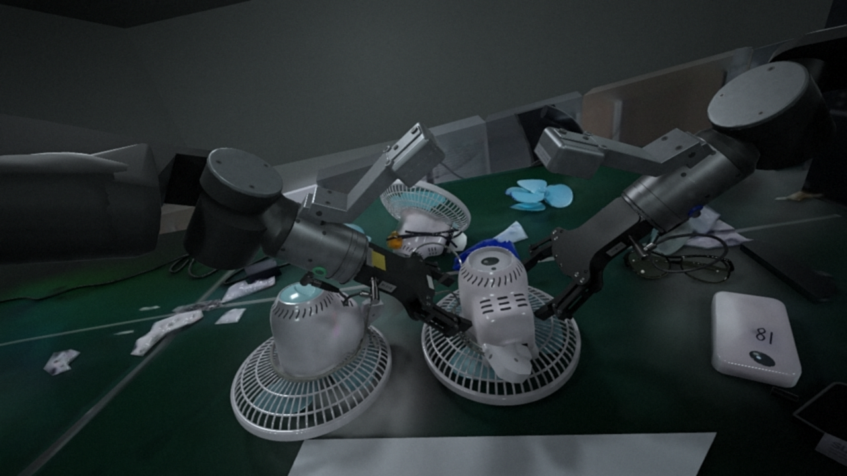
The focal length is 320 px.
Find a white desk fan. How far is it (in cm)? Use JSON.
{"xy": [497, 276], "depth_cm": 36.6}
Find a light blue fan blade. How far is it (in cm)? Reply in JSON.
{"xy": [555, 196], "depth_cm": 83.6}
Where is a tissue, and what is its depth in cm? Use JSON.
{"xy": [56, 359], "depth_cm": 62.8}
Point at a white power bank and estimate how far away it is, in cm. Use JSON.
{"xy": [757, 352], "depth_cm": 35.0}
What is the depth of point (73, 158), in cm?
19.3
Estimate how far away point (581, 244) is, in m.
0.354
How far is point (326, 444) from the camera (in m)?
0.370
